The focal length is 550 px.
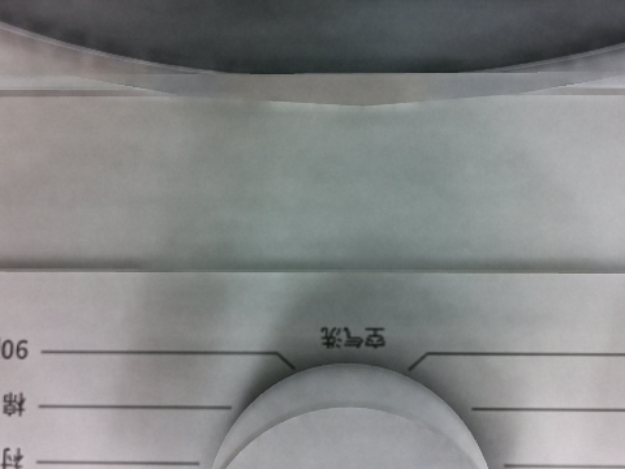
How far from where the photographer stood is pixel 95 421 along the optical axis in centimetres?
10.8

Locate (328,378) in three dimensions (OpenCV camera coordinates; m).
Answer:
(0.003, 0.026, 0.097)

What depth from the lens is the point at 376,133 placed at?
11.4 centimetres

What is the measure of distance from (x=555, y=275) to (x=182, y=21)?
0.106 meters

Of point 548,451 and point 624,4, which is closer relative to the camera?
point 548,451

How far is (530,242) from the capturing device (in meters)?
0.108

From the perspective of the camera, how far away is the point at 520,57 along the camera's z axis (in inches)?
5.12

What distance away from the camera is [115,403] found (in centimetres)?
10.8

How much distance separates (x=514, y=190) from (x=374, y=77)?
0.038 m

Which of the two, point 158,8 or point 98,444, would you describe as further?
point 158,8

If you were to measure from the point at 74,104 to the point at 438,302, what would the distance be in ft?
0.283

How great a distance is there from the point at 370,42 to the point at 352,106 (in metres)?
0.028

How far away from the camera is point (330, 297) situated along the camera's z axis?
10.7 cm

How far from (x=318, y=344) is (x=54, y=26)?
0.104 meters

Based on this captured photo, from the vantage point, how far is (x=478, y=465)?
0.277ft

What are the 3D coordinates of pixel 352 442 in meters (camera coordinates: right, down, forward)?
(0.006, 0.032, 0.084)

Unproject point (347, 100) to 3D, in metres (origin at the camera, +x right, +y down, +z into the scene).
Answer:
(0.007, -0.028, 0.115)

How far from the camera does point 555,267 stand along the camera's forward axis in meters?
0.107

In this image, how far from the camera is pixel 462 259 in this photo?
0.109 meters

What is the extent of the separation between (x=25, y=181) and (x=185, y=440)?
2.46 inches

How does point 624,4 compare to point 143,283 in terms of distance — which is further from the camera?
point 624,4
